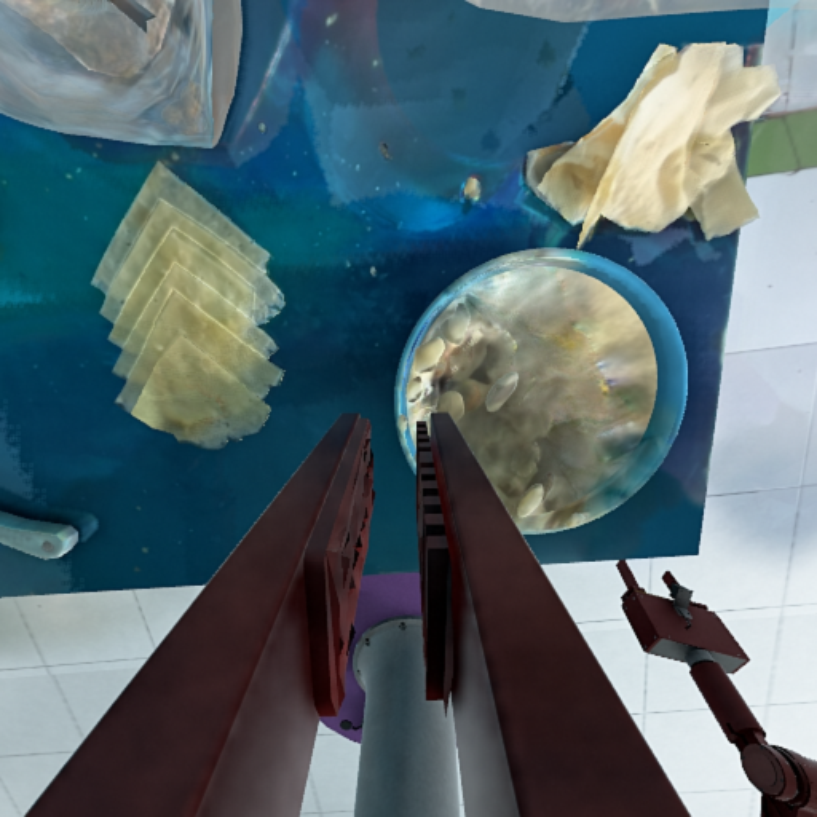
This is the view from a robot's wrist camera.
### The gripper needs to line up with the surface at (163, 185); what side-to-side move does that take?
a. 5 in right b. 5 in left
b. 5 in left

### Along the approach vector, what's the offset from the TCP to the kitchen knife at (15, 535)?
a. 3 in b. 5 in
b. 5 in

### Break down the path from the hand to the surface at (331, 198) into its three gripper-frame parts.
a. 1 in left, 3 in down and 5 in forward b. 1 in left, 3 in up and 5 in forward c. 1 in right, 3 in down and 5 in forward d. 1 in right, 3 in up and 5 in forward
b. 1 in left, 3 in up and 5 in forward

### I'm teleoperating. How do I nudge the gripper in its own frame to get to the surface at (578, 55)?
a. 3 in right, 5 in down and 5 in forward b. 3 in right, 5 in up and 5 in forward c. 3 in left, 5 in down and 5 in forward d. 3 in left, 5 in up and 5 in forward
b. 3 in right, 5 in up and 5 in forward

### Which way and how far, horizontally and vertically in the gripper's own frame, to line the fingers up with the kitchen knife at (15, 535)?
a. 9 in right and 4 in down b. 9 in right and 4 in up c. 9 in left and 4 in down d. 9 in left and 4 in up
c. 9 in left and 4 in down

